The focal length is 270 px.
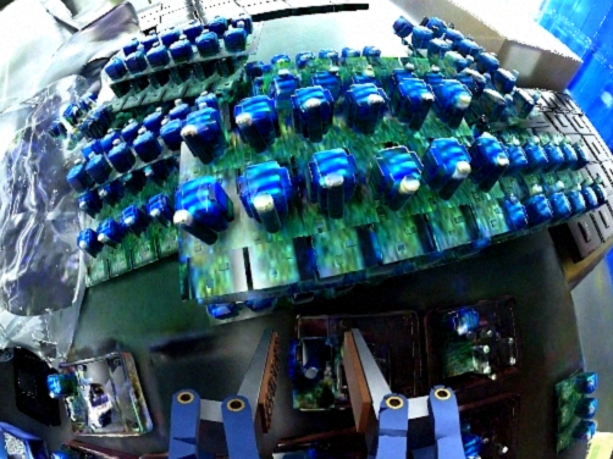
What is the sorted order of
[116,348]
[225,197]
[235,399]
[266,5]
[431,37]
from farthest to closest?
[266,5] → [431,37] → [116,348] → [225,197] → [235,399]

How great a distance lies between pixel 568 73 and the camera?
0.35 m

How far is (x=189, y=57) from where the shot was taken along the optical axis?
0.22 meters

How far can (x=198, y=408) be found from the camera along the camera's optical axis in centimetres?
7.1

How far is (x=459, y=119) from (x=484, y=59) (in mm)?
144

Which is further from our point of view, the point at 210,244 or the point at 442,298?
the point at 442,298

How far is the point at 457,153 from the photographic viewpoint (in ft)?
0.36

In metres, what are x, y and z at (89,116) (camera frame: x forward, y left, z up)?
(0.240, 0.271, 0.141)

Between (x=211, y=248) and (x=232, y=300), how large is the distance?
37 millimetres

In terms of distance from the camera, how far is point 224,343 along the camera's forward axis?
197mm

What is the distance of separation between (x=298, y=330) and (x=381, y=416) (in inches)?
4.76

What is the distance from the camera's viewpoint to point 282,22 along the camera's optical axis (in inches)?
16.75

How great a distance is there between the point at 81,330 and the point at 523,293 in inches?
17.72

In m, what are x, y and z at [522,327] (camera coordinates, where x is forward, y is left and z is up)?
(0.195, -0.213, -0.097)

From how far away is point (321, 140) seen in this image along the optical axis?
138 mm

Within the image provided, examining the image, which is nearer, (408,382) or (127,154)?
(408,382)

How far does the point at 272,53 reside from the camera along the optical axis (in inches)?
14.45

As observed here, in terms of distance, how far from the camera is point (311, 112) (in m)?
0.12

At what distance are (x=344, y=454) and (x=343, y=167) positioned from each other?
197 millimetres

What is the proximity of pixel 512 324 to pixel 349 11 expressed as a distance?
0.64 metres

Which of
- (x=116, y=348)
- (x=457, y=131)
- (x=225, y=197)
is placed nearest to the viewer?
(x=225, y=197)

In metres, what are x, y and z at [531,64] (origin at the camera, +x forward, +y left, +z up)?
(0.312, -0.425, 0.310)

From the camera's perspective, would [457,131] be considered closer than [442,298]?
Yes
